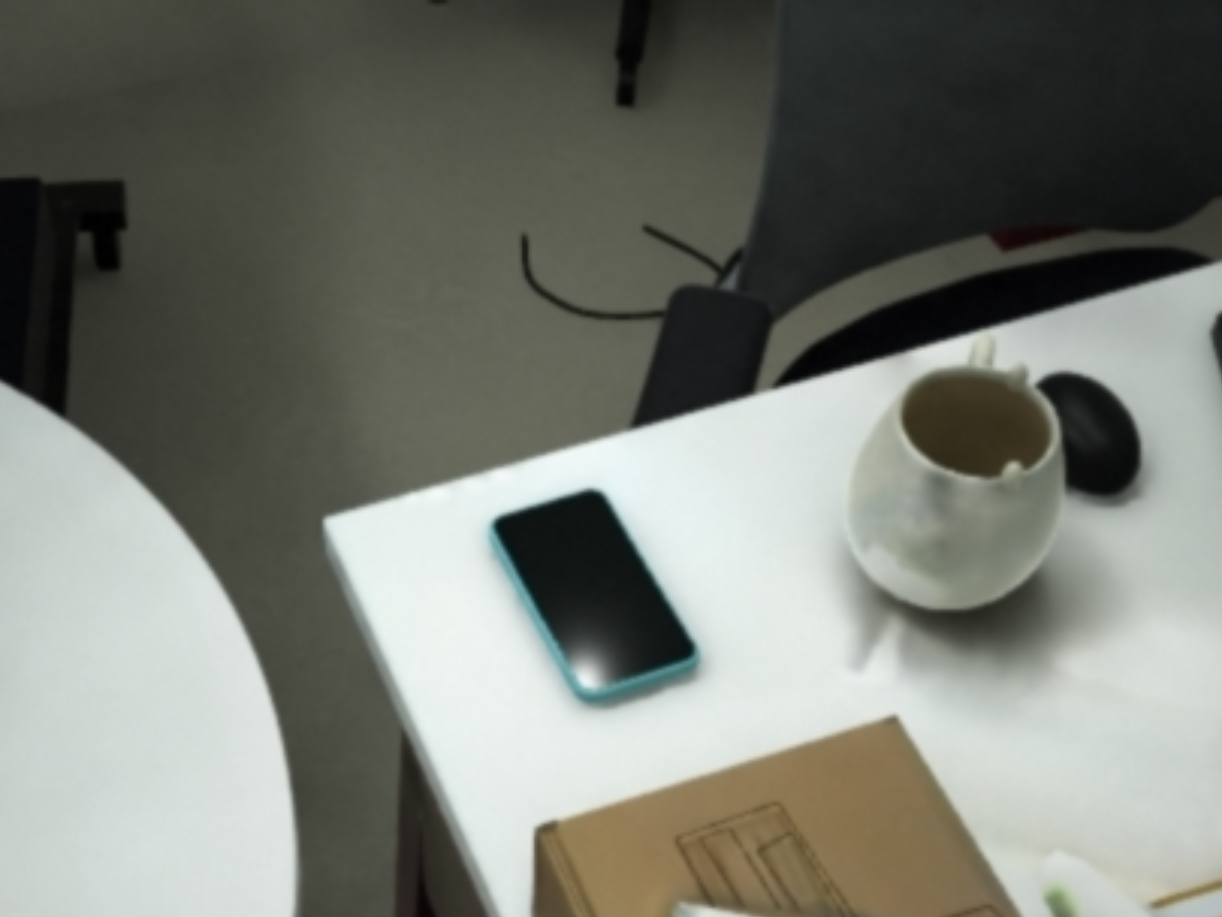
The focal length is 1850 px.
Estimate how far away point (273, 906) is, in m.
0.88
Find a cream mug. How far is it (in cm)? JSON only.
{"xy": [967, 469], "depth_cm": 103.7}
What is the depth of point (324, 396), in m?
2.17
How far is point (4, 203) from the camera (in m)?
2.04
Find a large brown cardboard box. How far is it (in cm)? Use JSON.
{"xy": [834, 828], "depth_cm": 81.8}
